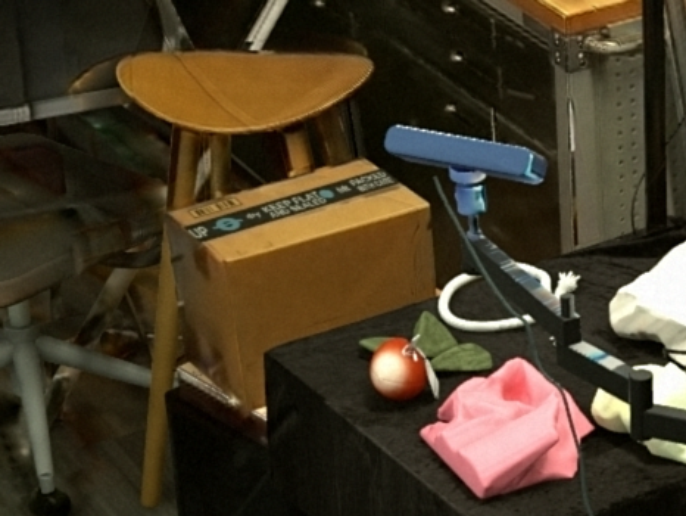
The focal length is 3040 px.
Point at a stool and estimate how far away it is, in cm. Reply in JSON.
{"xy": [187, 100], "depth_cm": 496.5}
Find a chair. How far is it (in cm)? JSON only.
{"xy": [15, 283], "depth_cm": 509.2}
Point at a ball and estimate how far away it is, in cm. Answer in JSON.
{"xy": [402, 366], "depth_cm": 377.7}
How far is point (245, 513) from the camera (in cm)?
456.5
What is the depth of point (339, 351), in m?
3.944
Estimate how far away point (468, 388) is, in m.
3.747
